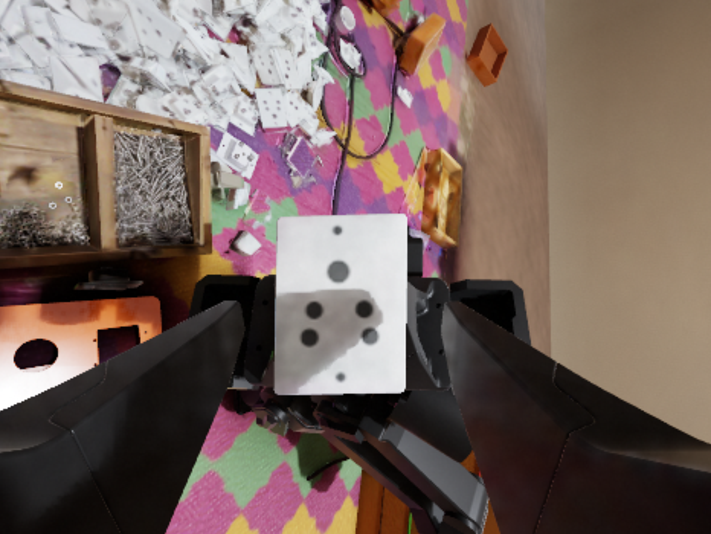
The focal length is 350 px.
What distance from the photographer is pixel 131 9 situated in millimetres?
381

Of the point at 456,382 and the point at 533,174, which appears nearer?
the point at 456,382

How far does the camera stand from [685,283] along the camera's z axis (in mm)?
1477

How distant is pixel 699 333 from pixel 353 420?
5.975ft

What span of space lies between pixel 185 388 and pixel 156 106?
439 millimetres

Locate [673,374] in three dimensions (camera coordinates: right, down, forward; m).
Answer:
(1.338, 0.453, 1.436)

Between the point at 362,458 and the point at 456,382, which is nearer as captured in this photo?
the point at 456,382

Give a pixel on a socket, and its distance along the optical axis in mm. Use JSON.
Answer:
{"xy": [316, 328], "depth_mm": 113}

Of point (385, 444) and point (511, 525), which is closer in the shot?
point (511, 525)

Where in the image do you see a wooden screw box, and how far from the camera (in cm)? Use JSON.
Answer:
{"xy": [66, 130], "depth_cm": 34.3}

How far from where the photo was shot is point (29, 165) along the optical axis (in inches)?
12.94

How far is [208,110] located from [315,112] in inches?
7.96

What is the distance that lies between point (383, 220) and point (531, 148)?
195.7 cm

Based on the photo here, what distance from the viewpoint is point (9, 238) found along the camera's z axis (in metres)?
0.328

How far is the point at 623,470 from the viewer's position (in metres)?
0.037

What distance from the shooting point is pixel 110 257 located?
0.354 m

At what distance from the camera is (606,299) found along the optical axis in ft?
5.424

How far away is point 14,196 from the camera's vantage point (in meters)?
0.325

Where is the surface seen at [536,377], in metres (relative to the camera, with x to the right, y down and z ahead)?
(0.030, 0.018, 0.057)
